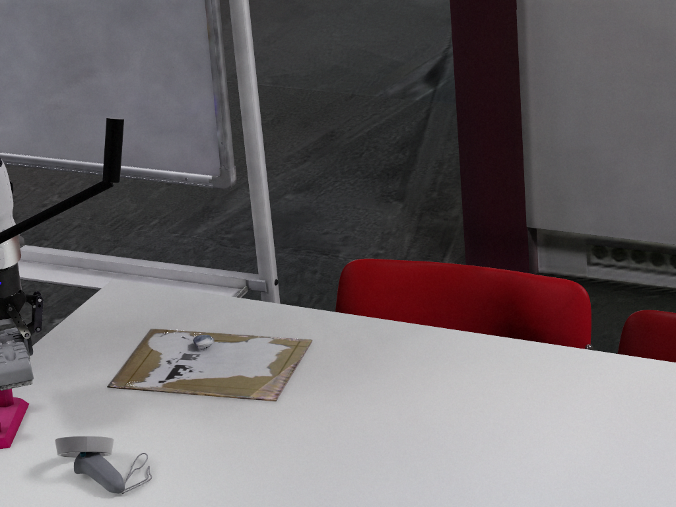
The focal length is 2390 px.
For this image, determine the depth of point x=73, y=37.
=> 4.30 m
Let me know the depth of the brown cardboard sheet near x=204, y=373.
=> 3.94 m
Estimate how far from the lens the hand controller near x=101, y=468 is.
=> 3.62 m
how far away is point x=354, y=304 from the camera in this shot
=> 4.23 m
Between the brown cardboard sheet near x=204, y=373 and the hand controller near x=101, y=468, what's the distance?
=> 0.37 m
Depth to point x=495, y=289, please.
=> 4.19 m
